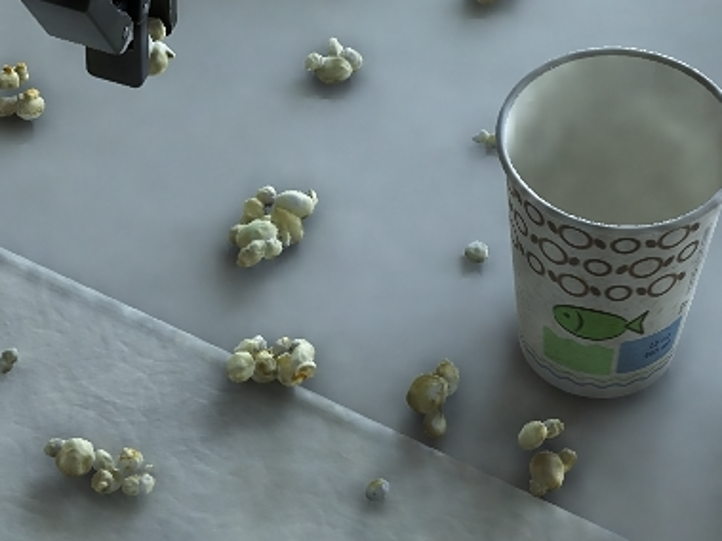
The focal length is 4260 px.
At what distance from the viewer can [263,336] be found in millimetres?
1602

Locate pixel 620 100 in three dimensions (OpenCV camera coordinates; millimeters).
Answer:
(95, -63, 1563)

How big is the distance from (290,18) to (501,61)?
0.087 m

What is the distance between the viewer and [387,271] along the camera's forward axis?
1625mm

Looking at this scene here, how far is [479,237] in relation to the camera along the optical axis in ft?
5.371

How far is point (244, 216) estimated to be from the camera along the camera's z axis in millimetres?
1632

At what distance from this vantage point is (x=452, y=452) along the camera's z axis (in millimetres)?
1570

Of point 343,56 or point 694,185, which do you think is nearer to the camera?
point 694,185

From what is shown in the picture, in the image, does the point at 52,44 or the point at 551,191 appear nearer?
the point at 551,191

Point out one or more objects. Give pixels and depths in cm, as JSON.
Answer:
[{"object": "popcorn", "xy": [296, 357], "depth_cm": 157.5}, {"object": "paper cup", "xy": [637, 149], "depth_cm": 157.8}]

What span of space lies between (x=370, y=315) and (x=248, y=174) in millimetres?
84

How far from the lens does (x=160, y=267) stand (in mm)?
1622

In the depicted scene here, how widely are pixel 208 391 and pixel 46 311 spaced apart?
0.236ft

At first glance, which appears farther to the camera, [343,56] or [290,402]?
[343,56]

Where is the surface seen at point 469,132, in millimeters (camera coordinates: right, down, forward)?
(43, -54, 1672)

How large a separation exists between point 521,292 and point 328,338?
8.2 cm

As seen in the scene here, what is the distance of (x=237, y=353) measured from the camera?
5.173 ft

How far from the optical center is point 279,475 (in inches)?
61.33
